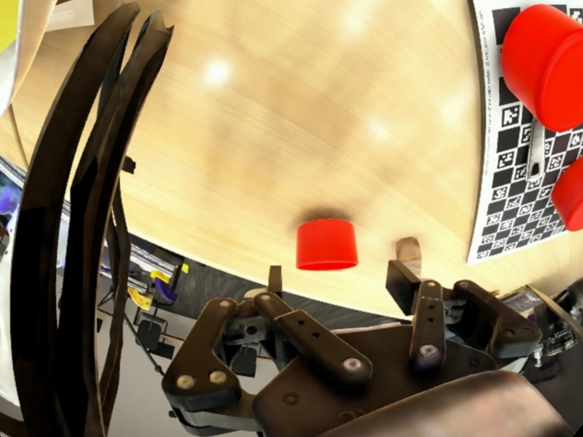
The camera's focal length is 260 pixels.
the surface at column 252, row 102 distance from lens: 13.7 centimeters
the small red measuring cup near column 334, row 244 distance from lens: 19.1 centimeters
the surface at column 181, row 77 distance from lens: 12.3 centimeters
the surface at column 417, row 114 distance from lens: 13.1 centimeters
the surface at column 541, row 92 distance from lens: 6.2 centimeters
the surface at column 317, row 187 distance from lens: 19.2 centimeters
